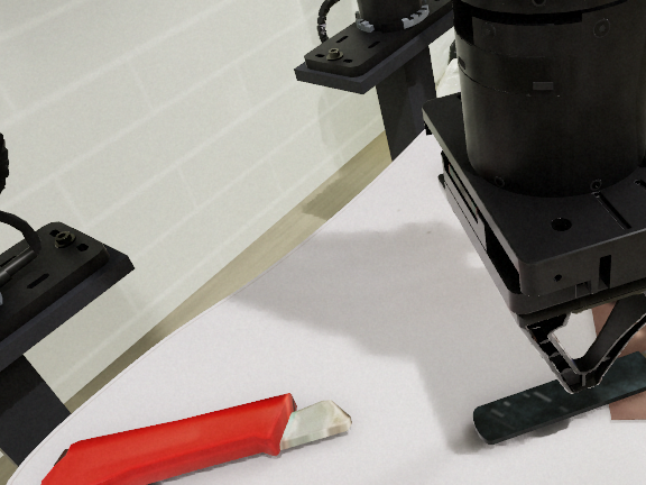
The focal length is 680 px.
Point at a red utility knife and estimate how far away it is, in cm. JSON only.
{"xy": [240, 431], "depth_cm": 31.8}
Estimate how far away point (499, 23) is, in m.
0.174
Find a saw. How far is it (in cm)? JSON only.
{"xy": [518, 412], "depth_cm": 31.3}
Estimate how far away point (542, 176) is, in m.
0.199
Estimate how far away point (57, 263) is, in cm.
45.0
